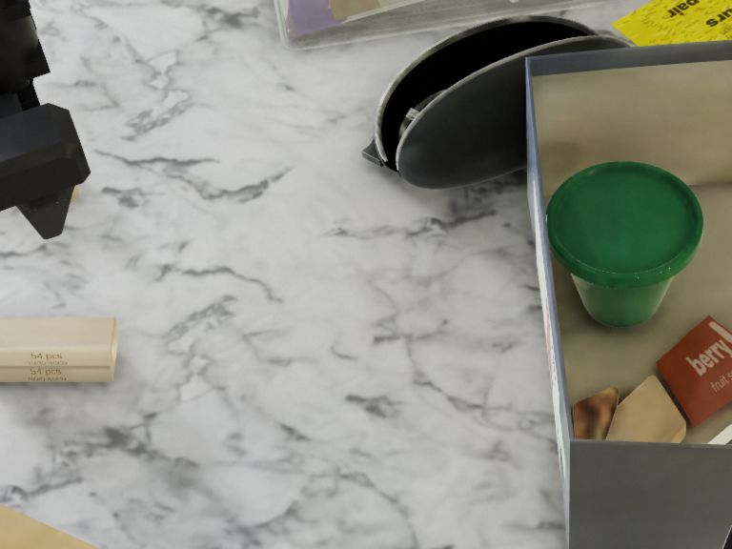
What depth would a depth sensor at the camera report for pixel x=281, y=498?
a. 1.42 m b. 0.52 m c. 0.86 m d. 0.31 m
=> a. 1.42 m
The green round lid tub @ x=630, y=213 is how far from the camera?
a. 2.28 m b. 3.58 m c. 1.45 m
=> c. 1.45 m
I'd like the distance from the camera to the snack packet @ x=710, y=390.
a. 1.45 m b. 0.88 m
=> a. 1.45 m
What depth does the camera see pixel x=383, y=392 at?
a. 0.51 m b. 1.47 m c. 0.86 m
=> b. 1.47 m
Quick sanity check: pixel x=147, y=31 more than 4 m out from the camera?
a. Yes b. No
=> b. No
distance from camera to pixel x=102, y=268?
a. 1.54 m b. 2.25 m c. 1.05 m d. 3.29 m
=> a. 1.54 m
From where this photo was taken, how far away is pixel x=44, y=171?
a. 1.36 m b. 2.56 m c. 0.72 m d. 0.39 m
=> a. 1.36 m
